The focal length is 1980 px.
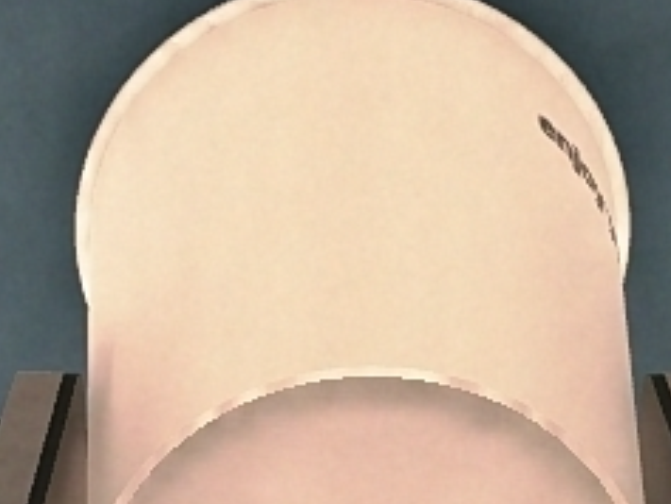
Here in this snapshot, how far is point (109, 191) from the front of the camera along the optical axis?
0.246m

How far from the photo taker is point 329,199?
0.204m

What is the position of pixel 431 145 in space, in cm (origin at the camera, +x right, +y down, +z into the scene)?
(1.1, -1.2, 21.6)

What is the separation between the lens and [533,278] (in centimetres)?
20.1

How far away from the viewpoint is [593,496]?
0.619ft

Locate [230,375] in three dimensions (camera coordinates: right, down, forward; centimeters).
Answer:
(-1.0, 1.1, 18.1)

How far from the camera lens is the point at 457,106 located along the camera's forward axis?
227 mm

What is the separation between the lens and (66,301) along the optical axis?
27.5 centimetres

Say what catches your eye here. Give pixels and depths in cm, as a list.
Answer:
- white paper cup (377, 414): 18.5 cm

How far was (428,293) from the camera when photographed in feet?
0.620

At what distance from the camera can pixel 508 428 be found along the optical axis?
0.609ft
